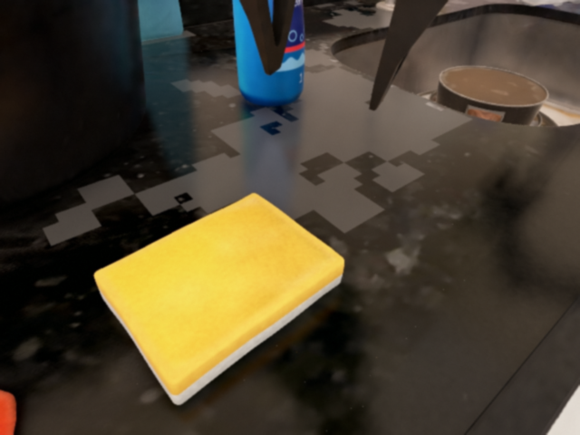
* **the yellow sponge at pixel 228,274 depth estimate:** 19.5 cm
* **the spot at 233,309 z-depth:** 17.9 cm
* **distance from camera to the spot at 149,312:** 17.6 cm
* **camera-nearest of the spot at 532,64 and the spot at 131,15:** the spot at 131,15
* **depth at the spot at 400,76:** 71.1 cm
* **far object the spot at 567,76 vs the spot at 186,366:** the spot at 567,76
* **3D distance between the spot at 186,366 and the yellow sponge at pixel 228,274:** 5.1 cm
